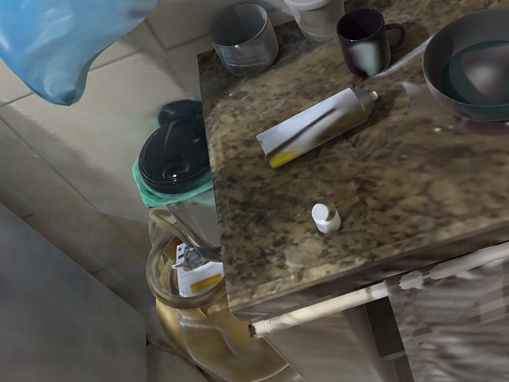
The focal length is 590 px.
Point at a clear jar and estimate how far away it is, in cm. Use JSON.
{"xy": [238, 35], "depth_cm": 114.1}
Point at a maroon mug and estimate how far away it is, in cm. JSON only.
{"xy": [373, 45], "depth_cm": 95.2}
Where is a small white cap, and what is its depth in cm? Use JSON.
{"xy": [328, 219], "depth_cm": 82.9}
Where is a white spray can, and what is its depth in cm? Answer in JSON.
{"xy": [295, 133], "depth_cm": 90.9}
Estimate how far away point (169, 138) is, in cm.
121.3
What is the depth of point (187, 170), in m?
1.15
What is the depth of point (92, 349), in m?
1.46
